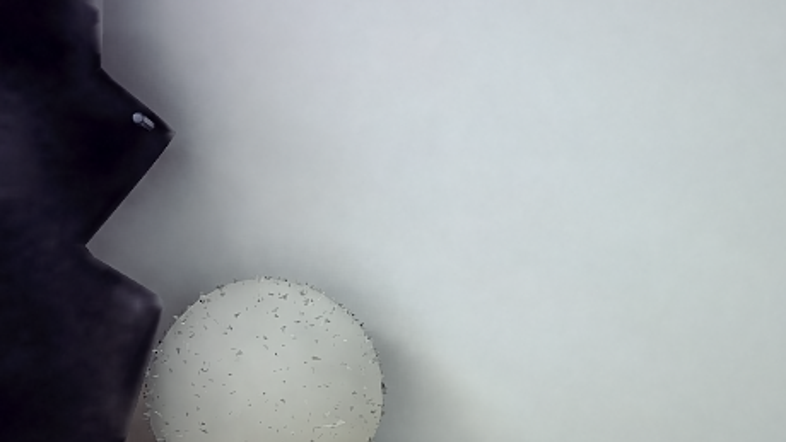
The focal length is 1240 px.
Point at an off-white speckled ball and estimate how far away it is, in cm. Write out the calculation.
Location: (262, 417)
Endpoints: (155, 436), (372, 343)
Span in pixels = √((372 − 155)² + (436 − 343)²) = 236 px
Physical span ≈ 3.8 cm
Depth = focal length × physical span ÷ span in pixels = 1240 × 3.8 ÷ 236 = 20.0 cm
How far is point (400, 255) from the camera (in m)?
0.222
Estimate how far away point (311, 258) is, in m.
0.229
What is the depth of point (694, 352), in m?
0.207
